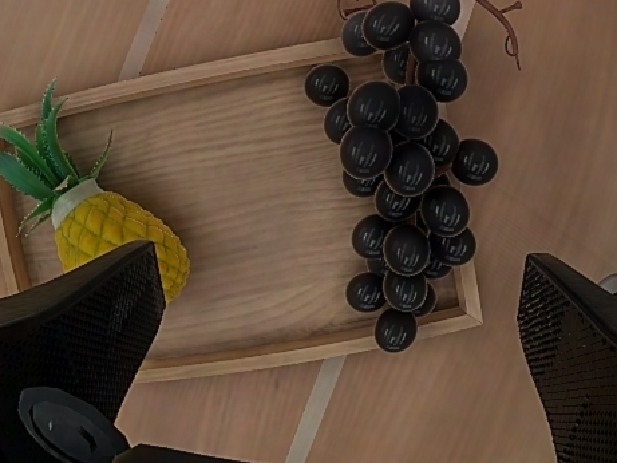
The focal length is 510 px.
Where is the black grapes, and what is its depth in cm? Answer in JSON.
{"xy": [402, 181], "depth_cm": 19.4}
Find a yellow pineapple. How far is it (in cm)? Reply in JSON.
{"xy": [68, 200], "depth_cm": 20.7}
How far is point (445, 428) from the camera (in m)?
0.28
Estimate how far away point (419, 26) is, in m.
0.20
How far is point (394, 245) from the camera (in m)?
0.21
